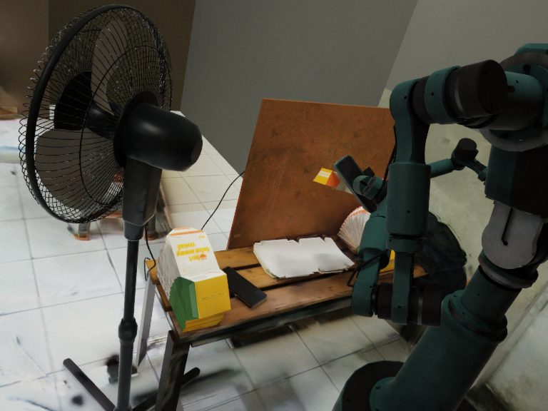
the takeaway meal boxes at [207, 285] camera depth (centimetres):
103.9
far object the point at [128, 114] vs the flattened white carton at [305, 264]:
flattened white carton at [305, 264]
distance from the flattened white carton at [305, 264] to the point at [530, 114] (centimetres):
88.6
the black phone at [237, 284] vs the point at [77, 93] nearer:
point at [77, 93]
